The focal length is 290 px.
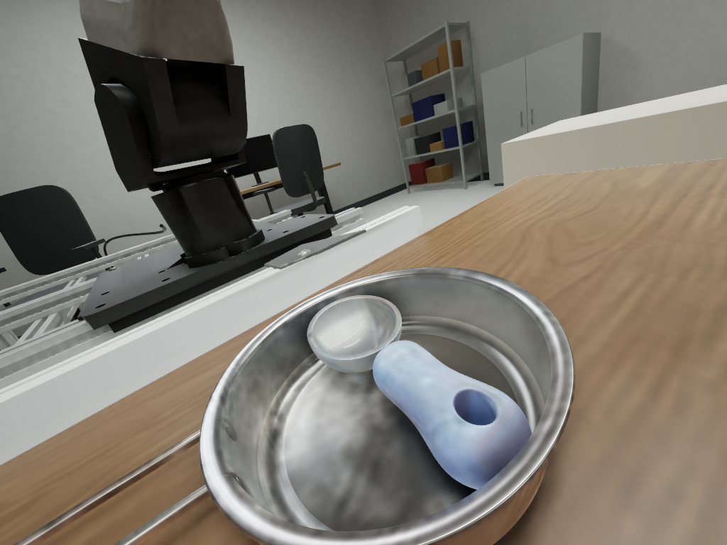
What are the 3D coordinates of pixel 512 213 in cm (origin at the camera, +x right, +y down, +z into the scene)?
(12.2, -4.8, 23.9)

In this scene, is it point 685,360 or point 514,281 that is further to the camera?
point 514,281

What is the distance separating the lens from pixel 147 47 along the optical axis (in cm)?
15.4

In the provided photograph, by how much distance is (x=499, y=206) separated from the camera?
0.880 ft

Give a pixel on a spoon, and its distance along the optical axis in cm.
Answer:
[441,405], 6.7 cm

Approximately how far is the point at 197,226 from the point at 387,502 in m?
0.215

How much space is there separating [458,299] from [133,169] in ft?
0.718

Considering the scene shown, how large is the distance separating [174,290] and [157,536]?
0.164 metres

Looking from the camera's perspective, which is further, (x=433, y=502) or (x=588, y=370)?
(x=588, y=370)

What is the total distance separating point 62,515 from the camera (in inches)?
2.37

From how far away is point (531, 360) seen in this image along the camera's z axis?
85 millimetres

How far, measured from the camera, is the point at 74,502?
3.68 inches

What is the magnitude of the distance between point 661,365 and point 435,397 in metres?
0.071

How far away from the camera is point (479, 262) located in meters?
0.175

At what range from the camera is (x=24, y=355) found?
0.624ft

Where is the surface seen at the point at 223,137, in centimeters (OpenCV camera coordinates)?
(-10.1, -9.8, 21.1)

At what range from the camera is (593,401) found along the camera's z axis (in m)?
0.080

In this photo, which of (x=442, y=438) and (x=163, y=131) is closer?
(x=442, y=438)
